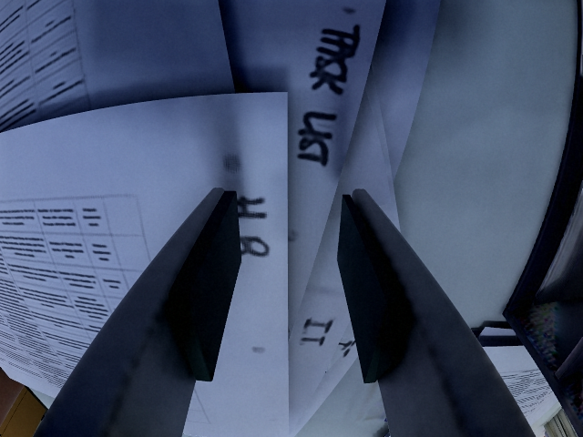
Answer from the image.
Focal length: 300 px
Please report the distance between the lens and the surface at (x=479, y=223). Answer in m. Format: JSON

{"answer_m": 0.129}

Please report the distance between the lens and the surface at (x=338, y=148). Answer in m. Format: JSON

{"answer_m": 0.100}

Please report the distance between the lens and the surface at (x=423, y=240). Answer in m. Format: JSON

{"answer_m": 0.133}

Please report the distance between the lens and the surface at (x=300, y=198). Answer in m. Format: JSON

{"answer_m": 0.108}

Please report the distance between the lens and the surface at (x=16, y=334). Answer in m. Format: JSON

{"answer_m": 0.133}

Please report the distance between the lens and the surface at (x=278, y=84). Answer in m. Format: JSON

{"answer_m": 0.091}

